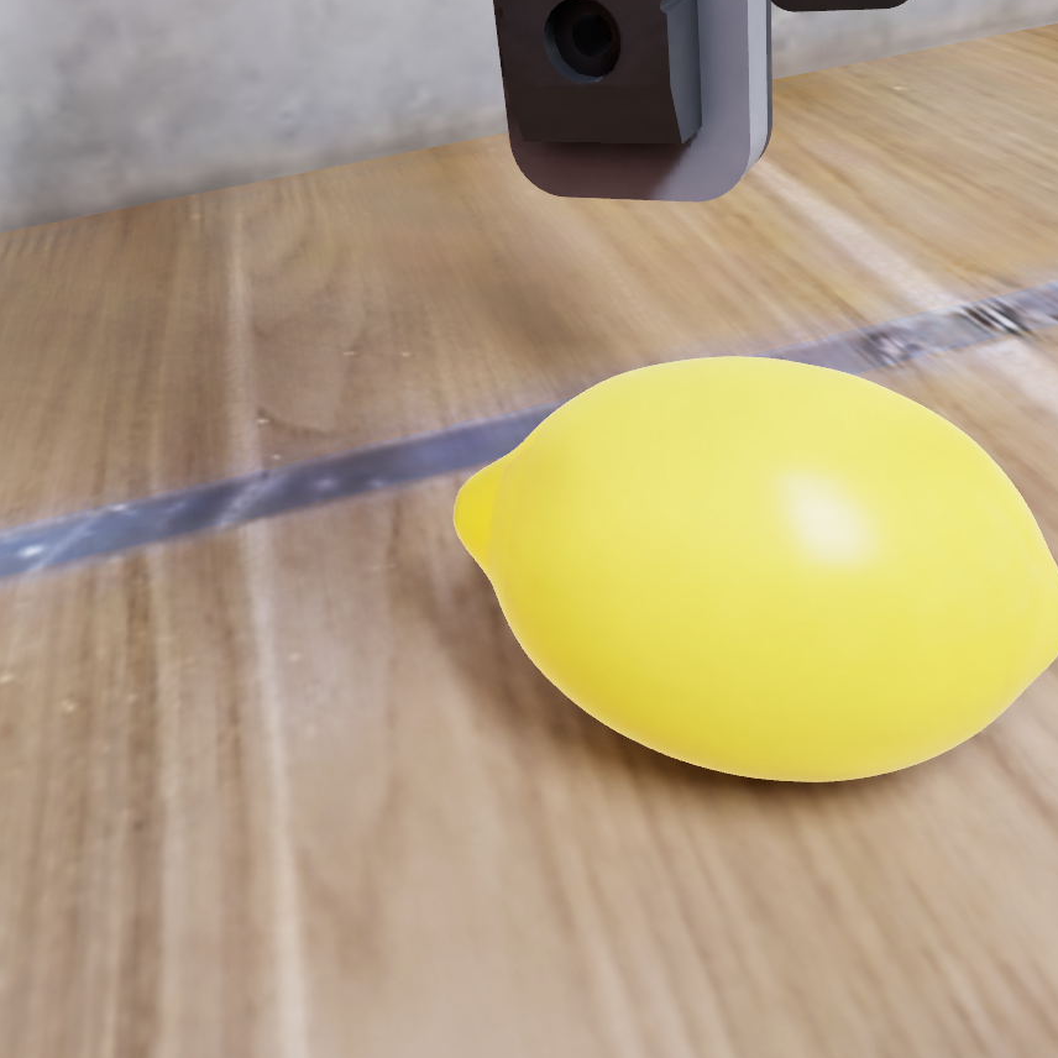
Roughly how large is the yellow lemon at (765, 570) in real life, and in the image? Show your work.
Physical span ≈ 6.3 cm
Edges: (558, 689), (981, 448)
Span in the image = √((981 − 558)² + (689 − 448)²) = 487 px
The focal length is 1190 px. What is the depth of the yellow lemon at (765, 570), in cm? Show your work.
Distance = focal length × physical span / span in the image = 1190 × 6.3 / 487 = 15.4 cm
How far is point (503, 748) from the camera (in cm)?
18.6
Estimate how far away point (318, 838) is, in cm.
17.6
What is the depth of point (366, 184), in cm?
42.9
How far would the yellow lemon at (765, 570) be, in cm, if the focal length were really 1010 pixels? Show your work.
Distance = focal length × physical span / span in the image = 1010 × 6.3 / 487 = 13.1 cm
